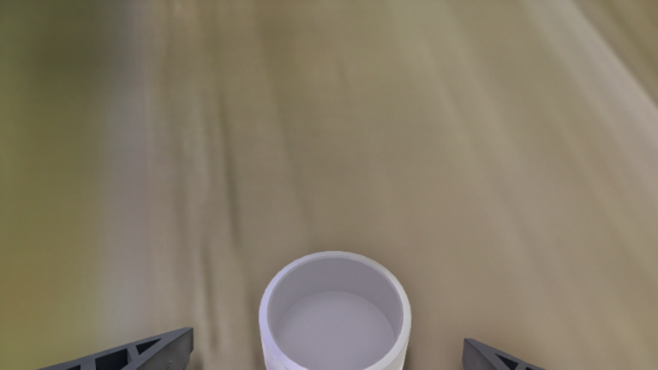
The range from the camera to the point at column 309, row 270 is five inches.
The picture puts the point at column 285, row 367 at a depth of four inches.
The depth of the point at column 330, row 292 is five inches.
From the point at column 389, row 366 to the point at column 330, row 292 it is one inch.
